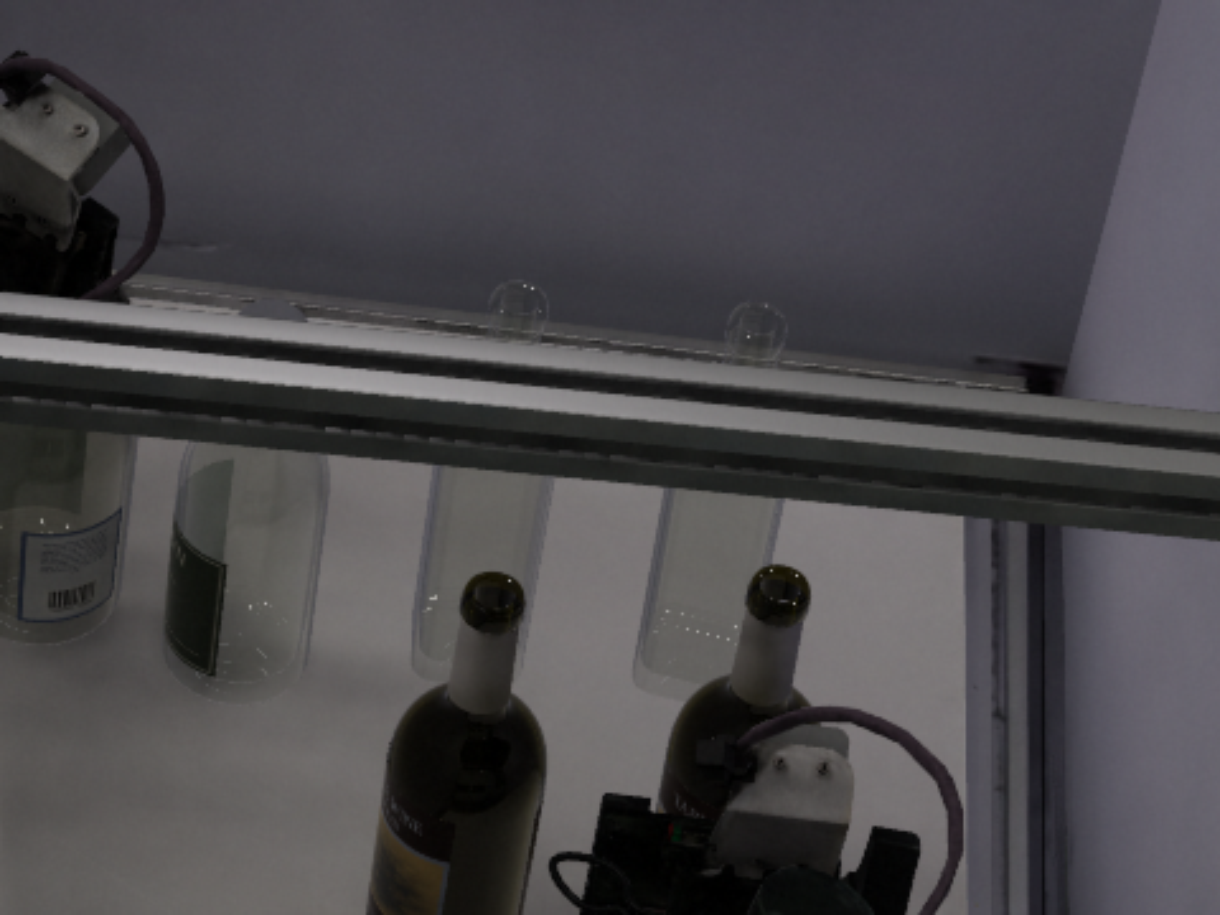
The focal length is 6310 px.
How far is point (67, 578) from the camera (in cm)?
316.1
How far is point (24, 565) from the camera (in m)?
3.150
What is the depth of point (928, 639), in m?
3.308
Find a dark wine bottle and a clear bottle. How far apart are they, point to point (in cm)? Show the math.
Dark wine bottle: pixel (496, 784), depth ≈ 293.2 cm
Clear bottle: pixel (257, 641), depth ≈ 316.9 cm
Offset in the image plane ≈ 14.4 cm
Depth offset = 316.9 - 293.2 = 23.7 cm
Total distance = √(offset in the image plane² + depth offset²) = √(14.4² + 23.7²) = 27.7 cm
